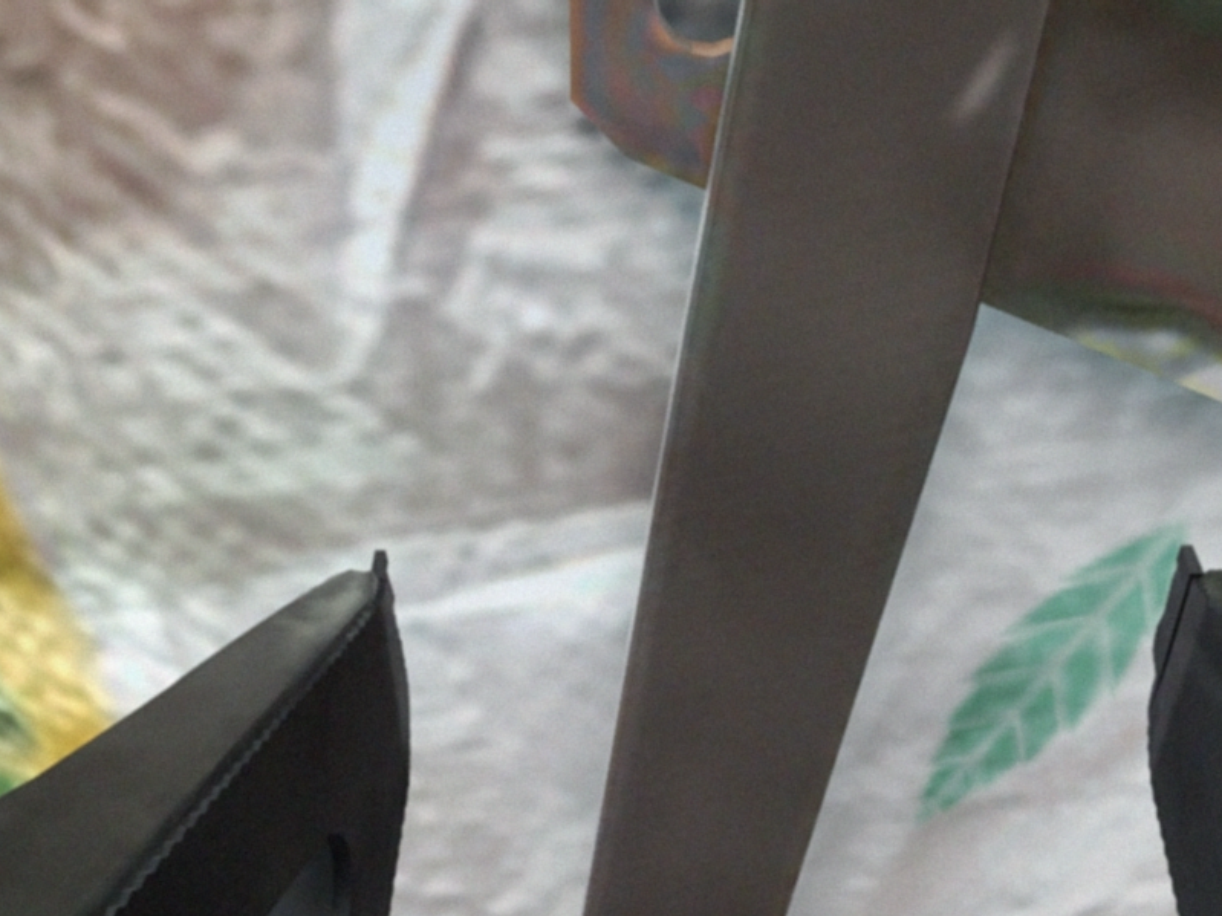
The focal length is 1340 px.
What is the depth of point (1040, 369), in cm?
12.9
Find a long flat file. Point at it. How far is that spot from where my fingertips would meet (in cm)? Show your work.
Where the fingertips would meet: at (776, 640), depth ≈ 9.6 cm
Long flat file: at (728, 707), depth ≈ 13.6 cm
Forward = object depth - fingertip depth = 13.6 - 9.6 = 4.0 cm
Right of the fingertips ≈ -0.2 cm
Down from the fingertips ≈ 1.1 cm
Total distance = √(forward² + right² + down²) = √(4.0² + (-0.2)² + 1.1²) = 4.2 cm
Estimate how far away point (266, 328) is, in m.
0.123
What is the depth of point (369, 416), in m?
0.128
